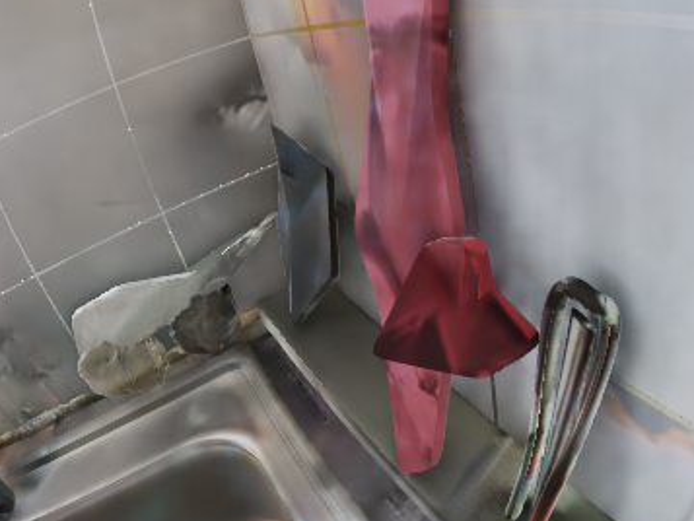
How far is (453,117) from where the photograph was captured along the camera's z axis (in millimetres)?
202

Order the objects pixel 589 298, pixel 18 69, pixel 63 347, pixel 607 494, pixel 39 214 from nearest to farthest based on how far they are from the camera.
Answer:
pixel 589 298 < pixel 607 494 < pixel 18 69 < pixel 39 214 < pixel 63 347

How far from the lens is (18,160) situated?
360 millimetres

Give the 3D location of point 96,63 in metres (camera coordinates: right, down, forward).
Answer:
(-0.229, -0.169, 0.364)

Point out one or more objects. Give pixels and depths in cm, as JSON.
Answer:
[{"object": "dark slab", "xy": [300, 172], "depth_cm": 37.6}, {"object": "plastic bag", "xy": [146, 298], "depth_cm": 43.2}, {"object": "long red utensil", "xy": [436, 269], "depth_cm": 19.6}]

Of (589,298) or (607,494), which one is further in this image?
(607,494)

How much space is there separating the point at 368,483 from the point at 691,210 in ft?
0.967

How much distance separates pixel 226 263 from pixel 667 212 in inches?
15.27

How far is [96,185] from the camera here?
15.96 inches

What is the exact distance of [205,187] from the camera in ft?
1.505

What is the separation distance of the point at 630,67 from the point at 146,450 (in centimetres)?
45.8

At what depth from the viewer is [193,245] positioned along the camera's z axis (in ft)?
1.558

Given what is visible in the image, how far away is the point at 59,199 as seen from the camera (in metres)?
0.392

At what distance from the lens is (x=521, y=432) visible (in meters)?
0.277

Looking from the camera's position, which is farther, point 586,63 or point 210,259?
point 210,259

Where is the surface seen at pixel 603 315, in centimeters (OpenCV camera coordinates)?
(9.0, 2.1, 15.2)

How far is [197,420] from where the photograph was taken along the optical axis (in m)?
0.421

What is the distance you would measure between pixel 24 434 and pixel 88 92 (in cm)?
37.2
